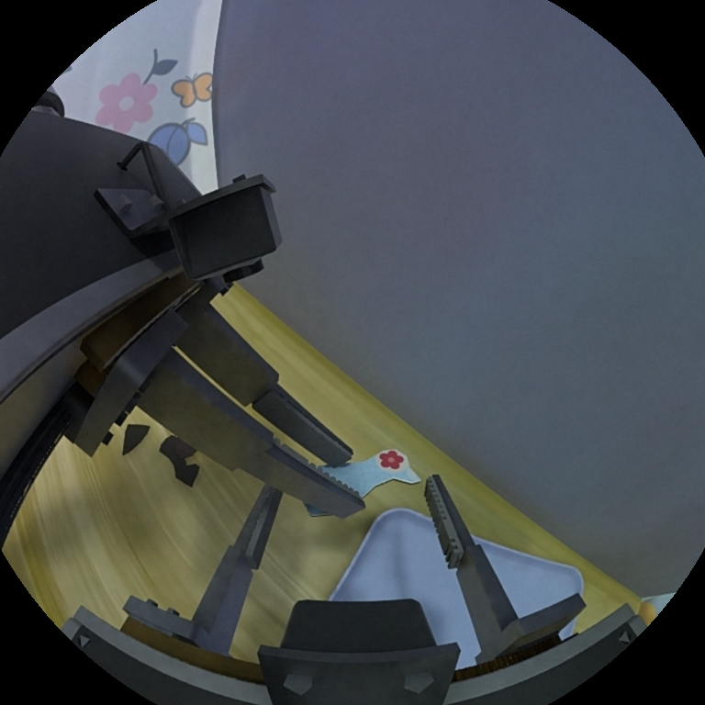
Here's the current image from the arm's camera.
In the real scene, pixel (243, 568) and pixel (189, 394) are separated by 7 cm, point to point.
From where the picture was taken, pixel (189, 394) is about 6 cm away.
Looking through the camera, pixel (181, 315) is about 8 cm away.
